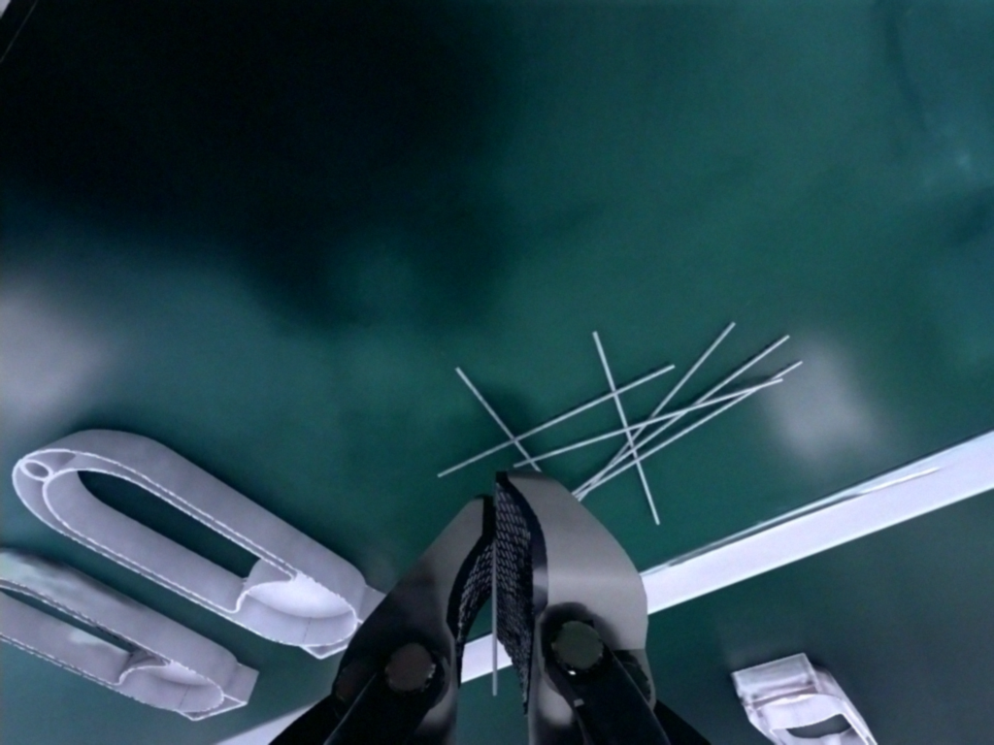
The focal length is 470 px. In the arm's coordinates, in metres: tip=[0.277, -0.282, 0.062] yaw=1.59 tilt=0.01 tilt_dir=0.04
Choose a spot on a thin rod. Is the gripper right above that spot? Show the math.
Thin rod: at (505, 444)
Spot straight below the gripper: (495, 374)
Error right in the picture ≈ 0.003 m
Error up in the picture ≈ -0.032 m
Picture right, in the arm's axes = (cos(yaw), sin(yaw)) = (cos(1.59), sin(1.59)) = (-0.019, 1.000)
Picture up, in the arm's axes = (-sin(yaw), cos(yaw)) = (-1.000, -0.019)
Move = error right × picture right + error up × picture up = 0.003 × (-0.019, 1.000) + (-0.032) × (-1.000, -0.019) = (0.032, 0.004) m
Goal = tip + move = (0.277, -0.282) + (0.032, 0.004) = (0.309, -0.278) m
Distance to move = √(0.032² + 0.004²) = 0.032 m
Lined up (within 0.02 m)? 0.032 ≥ 0.02, so no
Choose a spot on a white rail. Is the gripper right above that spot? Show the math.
White rail: at (674, 578)
Spot straight below the gripper: (495, 374)
Error right in the picture ≈ 0.093 m
Error up in the picture ≈ -0.127 m
Picture right, in the arm's axes = (cos(yaw), sin(yaw)) = (cos(1.59), sin(1.59)) = (-0.019, 1.000)
Picture up, in the arm's axes = (-sin(yaw), cos(yaw)) = (-1.000, -0.019)
Move = error right × picture right + error up × picture up = 0.093 × (-0.019, 1.000) + (-0.127) × (-1.000, -0.019) = (0.125, 0.095) m
Goal = tip + move = (0.277, -0.282) + (0.125, 0.095) = (0.402, -0.187) m
Distance to move = √(0.125² + 0.095²) = 0.157 m
Lined up (within 0.02 m)? 0.157 ≥ 0.02, so no
